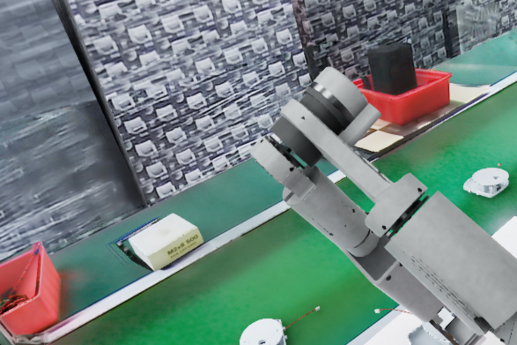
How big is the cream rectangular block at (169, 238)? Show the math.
Actual size ≈ 13.9 cm
Edge pixels: (139, 256), (193, 225)
Size in pixels = sqrt((193 - 139)^2 + (256 - 225)^2) = 62 px
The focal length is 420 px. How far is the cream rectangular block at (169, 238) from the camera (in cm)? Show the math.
Depth = focal length * actual size / size in pixels = 420 * 13.9 / 62 = 94.2 cm
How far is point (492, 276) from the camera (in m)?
0.267
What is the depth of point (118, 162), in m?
2.149
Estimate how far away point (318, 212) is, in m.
0.348
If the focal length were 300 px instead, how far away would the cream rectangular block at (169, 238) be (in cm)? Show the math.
Depth = focal length * actual size / size in pixels = 300 * 13.9 / 62 = 67.3 cm
